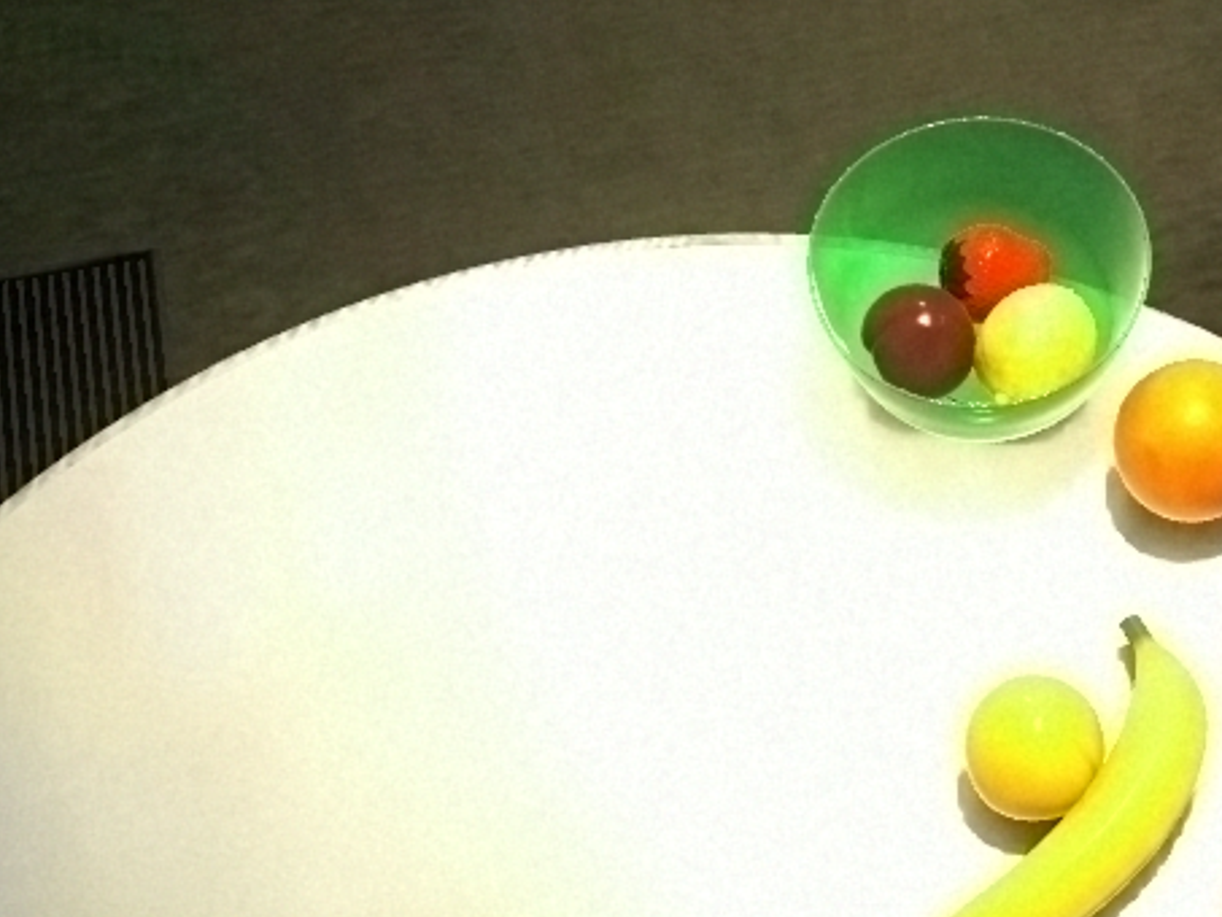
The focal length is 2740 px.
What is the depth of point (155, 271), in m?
2.578
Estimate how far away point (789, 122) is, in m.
2.635
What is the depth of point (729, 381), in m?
1.270
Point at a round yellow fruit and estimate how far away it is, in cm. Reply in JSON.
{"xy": [1012, 759], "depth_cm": 112.9}
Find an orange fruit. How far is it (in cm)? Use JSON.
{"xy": [1201, 422], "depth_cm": 117.3}
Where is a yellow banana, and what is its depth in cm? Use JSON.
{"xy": [1153, 775], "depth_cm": 113.6}
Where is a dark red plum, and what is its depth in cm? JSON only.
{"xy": [915, 346], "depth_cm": 121.6}
